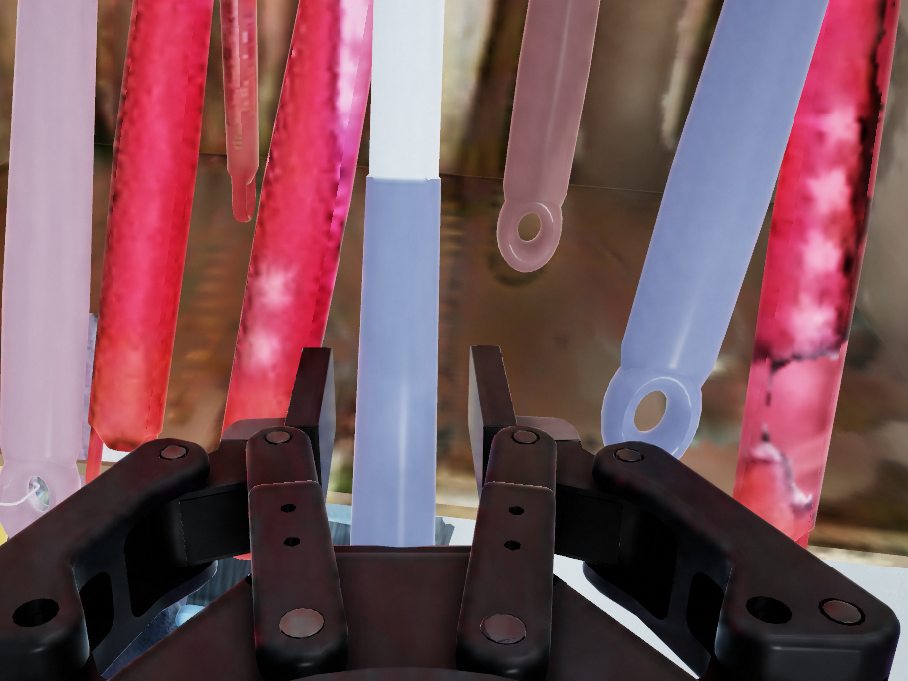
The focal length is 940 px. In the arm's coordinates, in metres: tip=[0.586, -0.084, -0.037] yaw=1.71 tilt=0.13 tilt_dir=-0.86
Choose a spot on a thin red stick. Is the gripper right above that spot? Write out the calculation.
Thin red stick: pixel (240, 78)
Going straight down, the gripper lands at: (402, 381)
Gap right in the picture ~ -0.079 m
Gap up in the picture ~ 0.033 m
Picture right, in the arm's axes = (cos(yaw), sin(yaw)) = (cos(1.71), sin(1.71)) = (-0.139, 0.990)
Picture up, in the arm's axes = (-sin(yaw), cos(yaw)) = (-0.990, -0.139)
Move = gap right * picture right + gap up * picture up = -0.079 * (-0.139, 0.990) + 0.033 * (-0.990, -0.139) = (-0.022, -0.083) m
Goal = tip + move = (0.586, -0.084) + (-0.022, -0.083) = (0.564, -0.167) m
Distance to move = sqrt((-0.022)**2 + (-0.083)**2) = 0.086 m
Lined up (within 0.02 m)? 0.086 >= 0.02, so no
